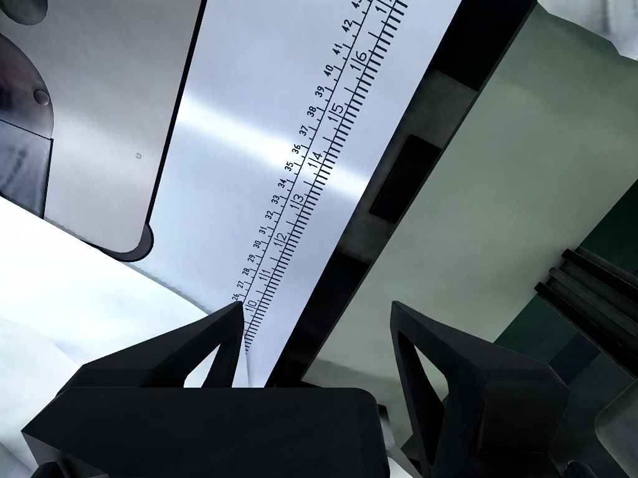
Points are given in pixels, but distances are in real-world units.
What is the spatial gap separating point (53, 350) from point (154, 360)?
0.193 meters

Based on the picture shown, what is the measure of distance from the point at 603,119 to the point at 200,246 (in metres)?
0.552

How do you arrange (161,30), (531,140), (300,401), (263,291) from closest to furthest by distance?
1. (300,401)
2. (161,30)
3. (263,291)
4. (531,140)

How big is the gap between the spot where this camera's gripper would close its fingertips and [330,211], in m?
0.059

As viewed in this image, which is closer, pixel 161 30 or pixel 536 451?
pixel 536 451

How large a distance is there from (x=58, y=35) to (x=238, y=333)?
15.7cm

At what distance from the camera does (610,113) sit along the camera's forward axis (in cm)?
44.1

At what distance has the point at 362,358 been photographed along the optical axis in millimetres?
605

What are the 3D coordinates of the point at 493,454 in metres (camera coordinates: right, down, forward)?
(0.042, 0.052, 0.078)

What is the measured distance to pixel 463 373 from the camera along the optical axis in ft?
0.268

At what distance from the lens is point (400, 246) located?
515 millimetres

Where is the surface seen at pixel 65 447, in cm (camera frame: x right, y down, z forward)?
(-4.8, 3.9, 6.1)

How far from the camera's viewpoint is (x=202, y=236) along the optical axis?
0.187 m

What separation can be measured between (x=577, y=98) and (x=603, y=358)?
1.270m

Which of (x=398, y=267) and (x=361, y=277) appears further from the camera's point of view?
(x=361, y=277)

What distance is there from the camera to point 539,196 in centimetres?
48.6

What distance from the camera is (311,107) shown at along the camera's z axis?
0.161 metres

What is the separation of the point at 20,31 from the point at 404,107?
0.591 ft

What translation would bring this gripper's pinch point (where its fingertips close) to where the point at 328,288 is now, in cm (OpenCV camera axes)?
(3.1, 13.3, 93.9)

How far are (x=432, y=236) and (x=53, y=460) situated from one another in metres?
0.504

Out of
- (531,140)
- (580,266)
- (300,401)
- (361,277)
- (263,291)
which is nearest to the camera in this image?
(300,401)

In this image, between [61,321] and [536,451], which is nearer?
[536,451]

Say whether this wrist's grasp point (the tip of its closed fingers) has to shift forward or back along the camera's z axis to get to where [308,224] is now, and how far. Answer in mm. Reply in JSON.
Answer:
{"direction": "forward", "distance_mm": 34}

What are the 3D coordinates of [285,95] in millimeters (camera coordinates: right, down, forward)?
(-17, -70, 158)

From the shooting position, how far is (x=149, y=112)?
16.0 centimetres

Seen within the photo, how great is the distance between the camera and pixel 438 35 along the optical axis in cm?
14.9

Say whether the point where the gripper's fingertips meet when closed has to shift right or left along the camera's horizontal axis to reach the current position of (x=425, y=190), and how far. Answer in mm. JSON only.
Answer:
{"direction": "right", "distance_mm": 159}
